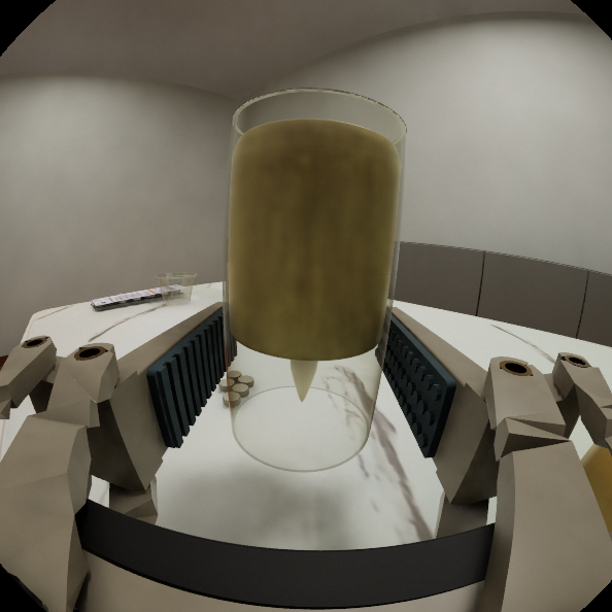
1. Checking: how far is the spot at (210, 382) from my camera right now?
7.3 centimeters
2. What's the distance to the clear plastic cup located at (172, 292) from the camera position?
39.0 centimeters
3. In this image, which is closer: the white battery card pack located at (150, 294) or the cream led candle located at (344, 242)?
the cream led candle
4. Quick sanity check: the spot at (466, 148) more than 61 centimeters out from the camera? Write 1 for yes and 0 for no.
1
